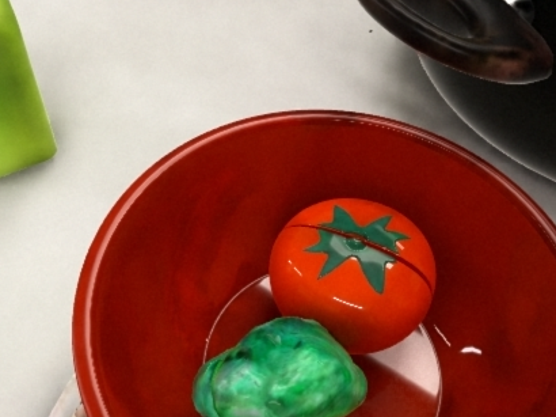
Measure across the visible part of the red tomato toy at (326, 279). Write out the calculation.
True size: about 5.5 cm
Edge pixels: (272, 249), (414, 329)
Size in pixels = sqrt((414 - 272)^2 + (329 - 249)^2) = 163 px
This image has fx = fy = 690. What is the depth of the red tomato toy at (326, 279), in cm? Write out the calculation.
Depth = focal length * true size / size in pixels = 690 * 5.5 / 163 = 23.3 cm
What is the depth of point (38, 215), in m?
0.31
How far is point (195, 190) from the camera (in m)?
0.25
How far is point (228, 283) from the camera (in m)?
0.27
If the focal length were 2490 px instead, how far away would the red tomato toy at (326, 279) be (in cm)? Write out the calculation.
Depth = focal length * true size / size in pixels = 2490 * 5.5 / 163 = 84.0 cm
